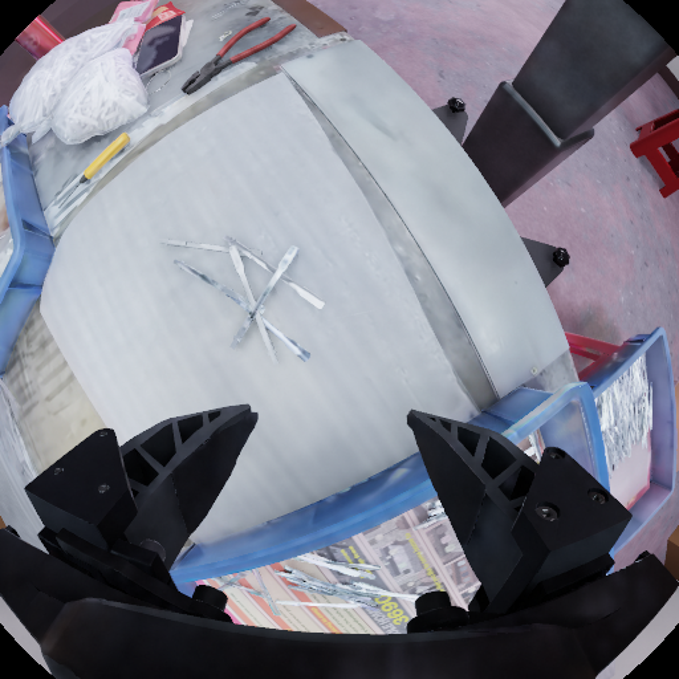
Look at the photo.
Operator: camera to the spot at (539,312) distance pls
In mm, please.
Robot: 233mm
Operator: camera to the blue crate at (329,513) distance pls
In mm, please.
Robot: 207mm
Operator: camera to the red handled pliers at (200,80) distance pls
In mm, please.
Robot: 228mm
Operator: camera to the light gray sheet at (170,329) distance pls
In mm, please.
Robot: 240mm
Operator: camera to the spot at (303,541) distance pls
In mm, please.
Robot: 166mm
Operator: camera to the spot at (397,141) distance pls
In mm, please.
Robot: 233mm
